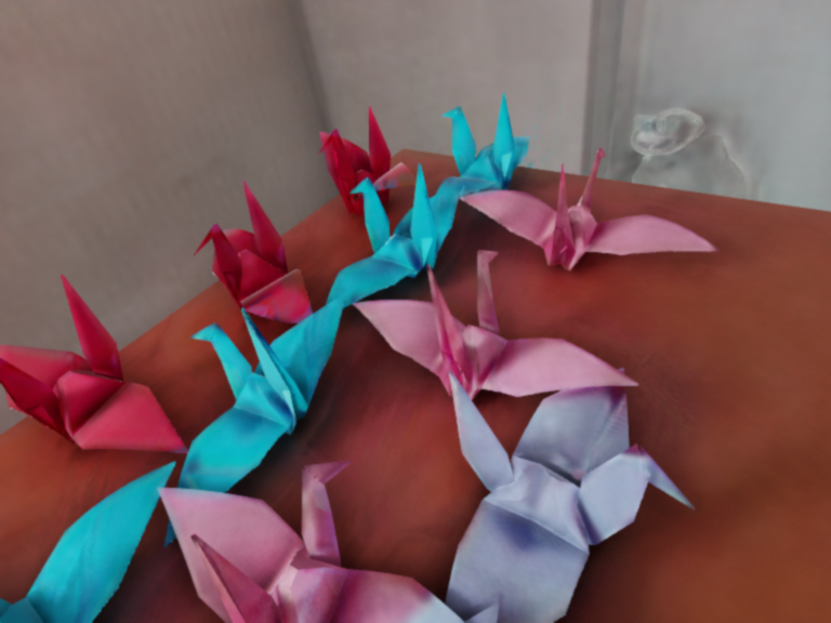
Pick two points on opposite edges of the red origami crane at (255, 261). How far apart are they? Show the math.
Actual size ≈ 4.0 cm
Edge pixels: (222, 283), (283, 244)
Size in pixels = √((283 - 222)² + (283 - 244)²) = 72 px
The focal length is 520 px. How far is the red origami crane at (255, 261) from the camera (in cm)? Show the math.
Distance = focal length × actual size / size in pixels = 520 × 4.0 / 72 = 28.9 cm
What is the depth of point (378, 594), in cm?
15.0
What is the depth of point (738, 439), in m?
0.187
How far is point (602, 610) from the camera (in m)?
0.153
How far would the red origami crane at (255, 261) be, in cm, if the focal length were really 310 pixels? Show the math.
Distance = focal length × actual size / size in pixels = 310 × 4.0 / 72 = 17.2 cm
